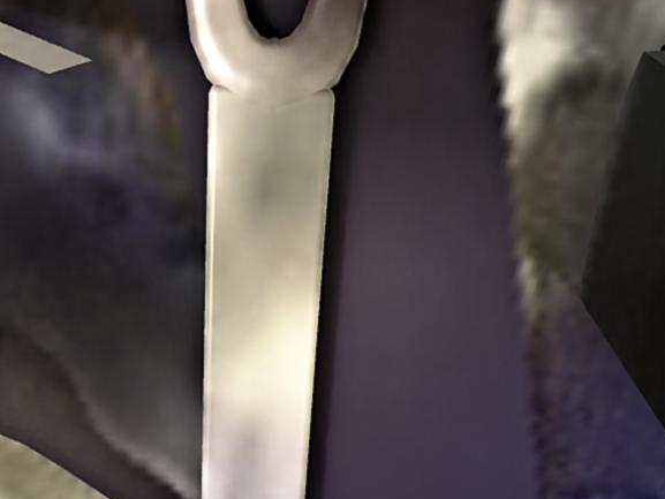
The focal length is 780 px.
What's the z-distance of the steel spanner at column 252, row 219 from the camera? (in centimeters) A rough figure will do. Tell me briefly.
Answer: The z-distance from the camera to the steel spanner at column 252, row 219 is 13cm.
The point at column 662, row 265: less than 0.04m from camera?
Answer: No.
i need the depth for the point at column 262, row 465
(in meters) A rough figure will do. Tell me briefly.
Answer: Relative to the camera, the point at column 262, row 465 sits at a depth of 0.14m.
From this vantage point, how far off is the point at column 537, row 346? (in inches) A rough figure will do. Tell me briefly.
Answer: From the viewpoint of this photo, the point at column 537, row 346 is 6in away.
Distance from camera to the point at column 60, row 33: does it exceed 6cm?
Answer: Yes.
